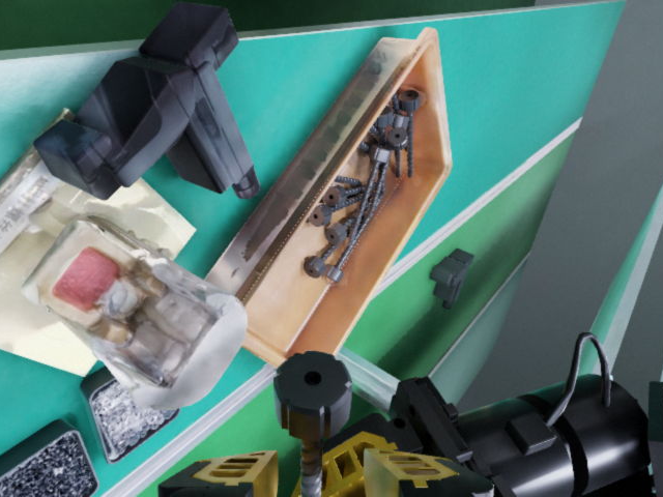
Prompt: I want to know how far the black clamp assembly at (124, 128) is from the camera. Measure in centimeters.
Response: 25.6 cm

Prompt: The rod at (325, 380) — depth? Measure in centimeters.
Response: 14.7 cm

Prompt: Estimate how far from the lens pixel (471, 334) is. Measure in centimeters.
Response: 178.9 cm

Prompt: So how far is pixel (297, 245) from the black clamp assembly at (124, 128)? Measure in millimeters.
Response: 308 mm

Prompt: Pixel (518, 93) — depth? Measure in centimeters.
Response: 103.8 cm

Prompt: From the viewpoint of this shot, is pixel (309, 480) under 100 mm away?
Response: No

